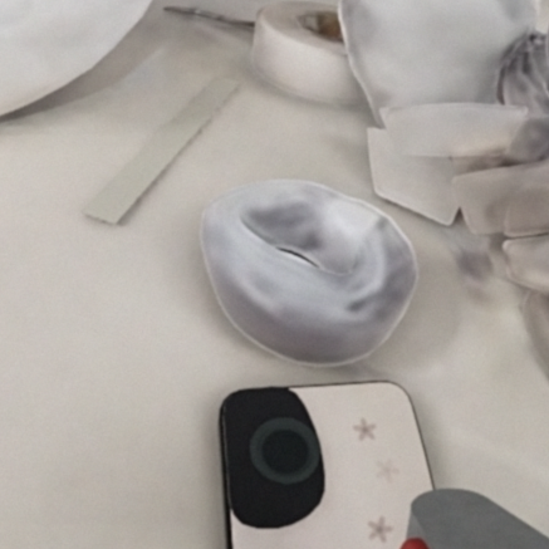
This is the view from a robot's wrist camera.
Measure the straight-line distance from the flat strip at 138,175 to the packed grey strap coil at 357,308. [inches] Round it. Digits only.
6

depth from camera for the flat strip at 138,175
[inches] Round it. Digits only.
10

From this vantage point, how far off is the packed grey strap coil at 357,308 in inches? Round it. Digits only.
7

